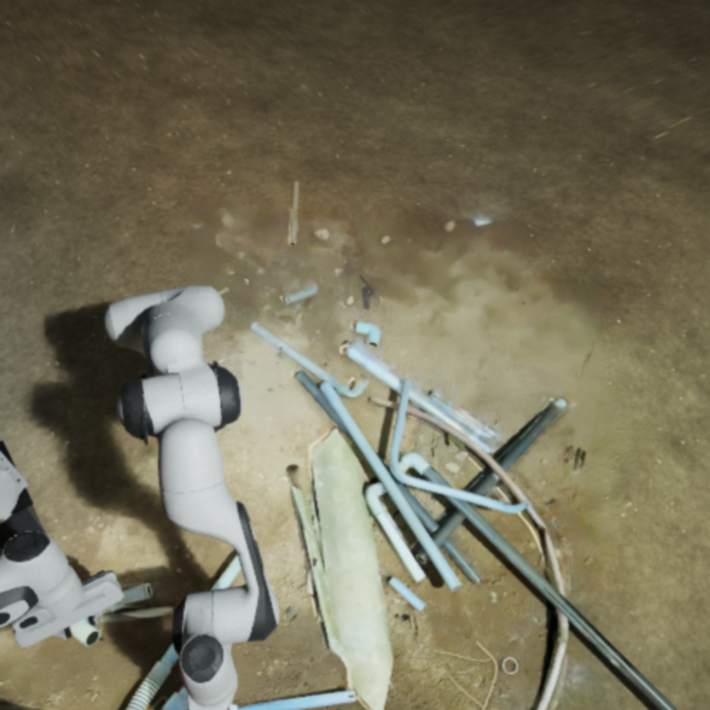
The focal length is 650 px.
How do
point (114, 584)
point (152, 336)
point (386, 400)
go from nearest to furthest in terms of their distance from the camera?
point (152, 336) → point (114, 584) → point (386, 400)

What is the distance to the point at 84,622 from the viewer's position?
1310 millimetres

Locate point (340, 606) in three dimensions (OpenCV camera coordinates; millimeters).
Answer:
(-33, 583, 1480)

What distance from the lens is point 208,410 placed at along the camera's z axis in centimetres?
114.9

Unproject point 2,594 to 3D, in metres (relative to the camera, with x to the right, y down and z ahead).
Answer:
(-0.603, 0.409, 1.107)

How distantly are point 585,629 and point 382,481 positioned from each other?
22.74 inches

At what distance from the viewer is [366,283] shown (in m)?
2.021

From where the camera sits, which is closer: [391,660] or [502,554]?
[391,660]

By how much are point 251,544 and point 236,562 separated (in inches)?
16.62

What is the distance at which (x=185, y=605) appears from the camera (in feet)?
3.712

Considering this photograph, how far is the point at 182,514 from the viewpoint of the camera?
1078 millimetres

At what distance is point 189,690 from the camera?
1.063m

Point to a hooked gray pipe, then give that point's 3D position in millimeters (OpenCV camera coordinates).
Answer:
(316,369), at (-107, 41, 1815)

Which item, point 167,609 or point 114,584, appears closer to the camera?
point 114,584

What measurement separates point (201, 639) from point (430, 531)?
2.308ft

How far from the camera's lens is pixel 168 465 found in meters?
1.072

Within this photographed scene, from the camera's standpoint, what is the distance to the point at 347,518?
5.280 feet

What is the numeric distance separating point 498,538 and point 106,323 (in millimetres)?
1022
